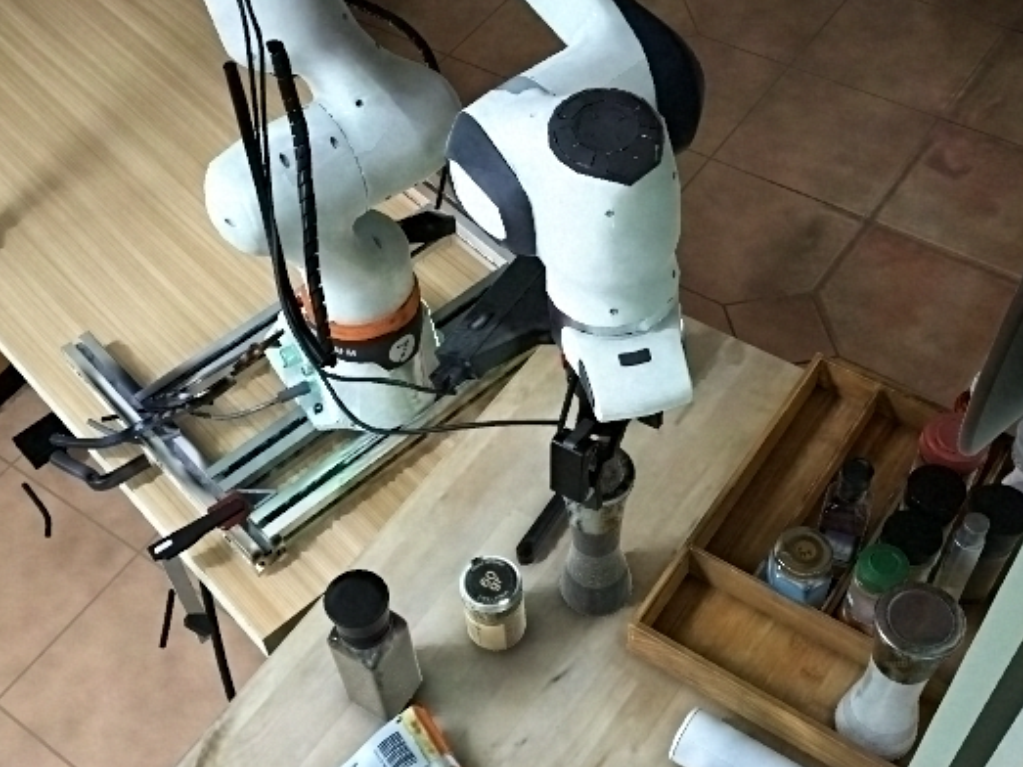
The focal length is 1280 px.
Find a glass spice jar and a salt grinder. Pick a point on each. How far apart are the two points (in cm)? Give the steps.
Glass spice jar: pixel (353, 640), depth ≈ 103.6 cm
Salt grinder: pixel (900, 664), depth ≈ 93.9 cm
Offset across the image ≈ 40.9 cm
Depth offset = 103.6 − 93.9 = 9.7 cm
Straight-line distance = √(offset across the image² + depth offset²) = √(40.9² + 9.7²) = 42.0 cm
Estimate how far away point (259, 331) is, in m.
1.508
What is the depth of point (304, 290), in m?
1.317
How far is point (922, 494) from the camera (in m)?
1.086
